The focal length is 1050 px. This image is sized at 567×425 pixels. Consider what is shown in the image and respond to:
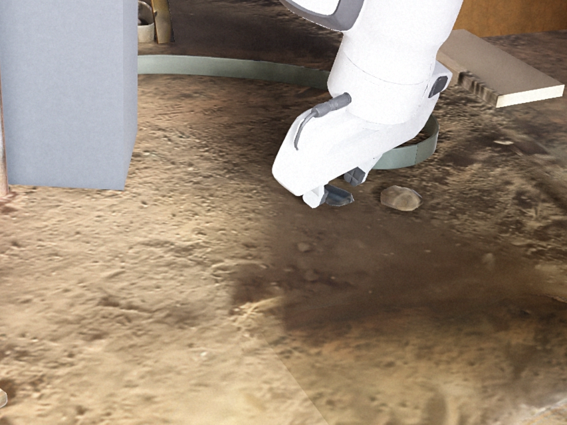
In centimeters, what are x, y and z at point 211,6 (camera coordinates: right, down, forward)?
(-10.4, -29.9, 152.6)

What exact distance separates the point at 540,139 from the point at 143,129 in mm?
458

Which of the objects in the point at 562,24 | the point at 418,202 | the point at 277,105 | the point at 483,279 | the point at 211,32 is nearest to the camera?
the point at 483,279

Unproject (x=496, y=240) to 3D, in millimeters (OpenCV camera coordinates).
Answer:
(207, 27, 1015)

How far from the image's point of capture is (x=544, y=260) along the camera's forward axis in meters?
0.988

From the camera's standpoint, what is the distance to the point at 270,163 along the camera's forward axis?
113.3 centimetres

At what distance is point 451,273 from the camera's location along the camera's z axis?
0.959 metres

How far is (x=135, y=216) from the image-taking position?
101.2 centimetres

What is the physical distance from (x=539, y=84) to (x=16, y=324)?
76.8 centimetres

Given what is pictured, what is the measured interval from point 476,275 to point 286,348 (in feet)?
0.698

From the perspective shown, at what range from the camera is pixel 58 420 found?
29.75 inches

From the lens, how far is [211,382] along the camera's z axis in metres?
0.804

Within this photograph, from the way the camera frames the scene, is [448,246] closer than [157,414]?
No

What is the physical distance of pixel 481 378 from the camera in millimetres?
835

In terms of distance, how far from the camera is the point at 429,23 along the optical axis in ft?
2.909

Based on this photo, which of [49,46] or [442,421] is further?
[49,46]

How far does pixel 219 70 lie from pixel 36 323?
0.541 m

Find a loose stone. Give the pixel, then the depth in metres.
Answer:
[391,198], 1.052 metres
